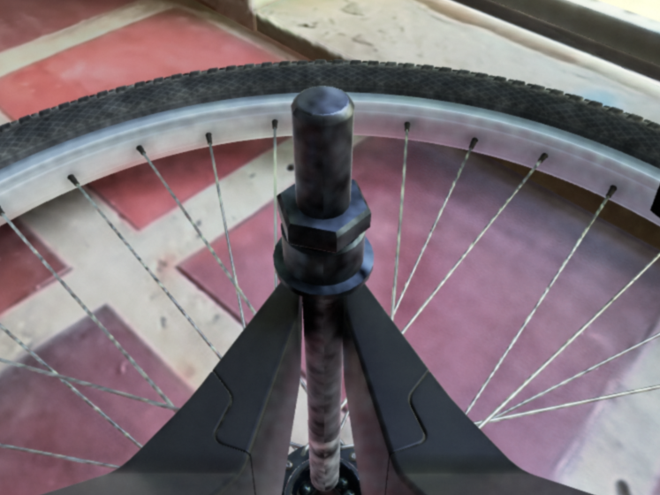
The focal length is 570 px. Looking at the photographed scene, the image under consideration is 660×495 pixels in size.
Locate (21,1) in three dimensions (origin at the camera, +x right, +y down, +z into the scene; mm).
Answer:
(-327, -261, 605)

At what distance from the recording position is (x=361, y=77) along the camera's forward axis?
15.80 inches

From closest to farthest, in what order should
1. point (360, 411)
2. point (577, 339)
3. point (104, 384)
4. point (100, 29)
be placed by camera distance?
1. point (360, 411)
2. point (104, 384)
3. point (577, 339)
4. point (100, 29)

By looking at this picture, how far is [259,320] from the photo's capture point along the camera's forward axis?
4.17 inches

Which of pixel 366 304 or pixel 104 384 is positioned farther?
pixel 104 384

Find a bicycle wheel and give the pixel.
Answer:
[103,145]

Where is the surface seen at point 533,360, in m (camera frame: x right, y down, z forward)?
(0.115, 0.064, 0.325)

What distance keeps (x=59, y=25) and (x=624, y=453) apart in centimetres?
60.1

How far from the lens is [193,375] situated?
31.3 centimetres

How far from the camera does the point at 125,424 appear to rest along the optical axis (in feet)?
0.959

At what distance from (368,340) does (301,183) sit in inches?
1.20

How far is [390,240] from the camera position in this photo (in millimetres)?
385

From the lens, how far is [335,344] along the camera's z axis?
122 millimetres

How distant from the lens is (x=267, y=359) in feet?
0.312

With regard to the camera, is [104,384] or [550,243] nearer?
[104,384]

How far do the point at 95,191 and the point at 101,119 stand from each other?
5.9cm

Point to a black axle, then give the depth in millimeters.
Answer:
(309,256), 96 millimeters

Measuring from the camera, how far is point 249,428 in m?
0.080

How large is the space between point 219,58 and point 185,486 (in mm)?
521
